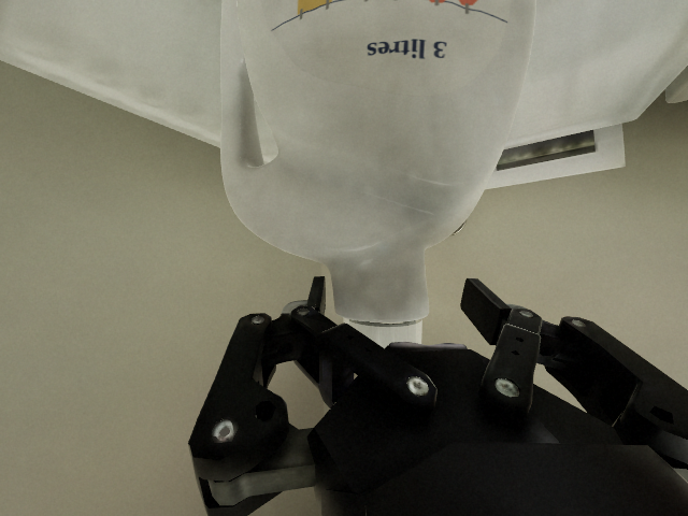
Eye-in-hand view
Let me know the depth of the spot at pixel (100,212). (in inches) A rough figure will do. Estimated at 18 inches.
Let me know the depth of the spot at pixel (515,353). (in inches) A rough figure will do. Estimated at 3 inches.
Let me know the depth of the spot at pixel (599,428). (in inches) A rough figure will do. Estimated at 3 inches.
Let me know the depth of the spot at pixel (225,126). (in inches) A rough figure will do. Estimated at 7 inches.
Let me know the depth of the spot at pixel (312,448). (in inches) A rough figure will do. Estimated at 3 inches.
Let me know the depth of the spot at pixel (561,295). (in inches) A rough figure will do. Estimated at 24 inches.
